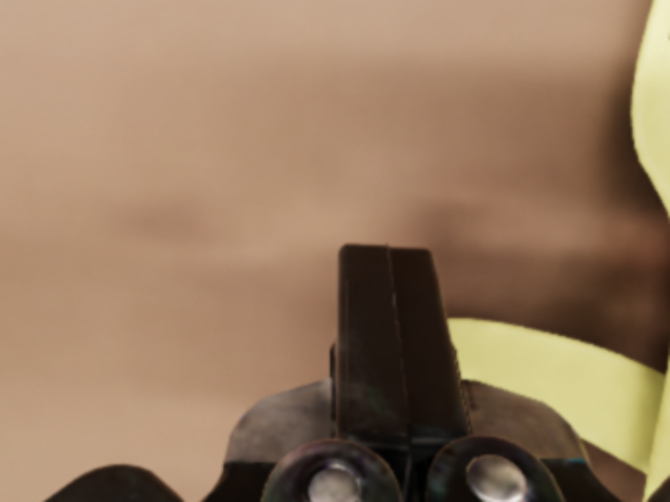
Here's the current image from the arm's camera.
(1) Tell which is farther away: pixel (x=455, y=291) or pixel (x=659, y=113). Answer in a sentence.
Solution: Pixel (x=455, y=291) lies farther out.
(2) More than 0.28 m between the camera and pixel (x=631, y=83)? (Y/N)
Solution: N.
(3) Does pixel (x=589, y=91) fall at a range of less than 0.07 m from the camera? (Y/N)
Solution: N.
(4) Give me the direct distance from pixel (x=641, y=323) to pixel (x=631, y=83). (in m) Tell me briefly.
Solution: 0.058 m or so.
(5) Depth to pixel (x=269, y=12), please. (in m) Tell me briefly.
Solution: Depth: 0.117 m.
(6) Of pixel (x=641, y=323) and pixel (x=443, y=414), which sits deeper in the scene? Answer in a sentence.
Solution: Pixel (x=641, y=323) is further away.
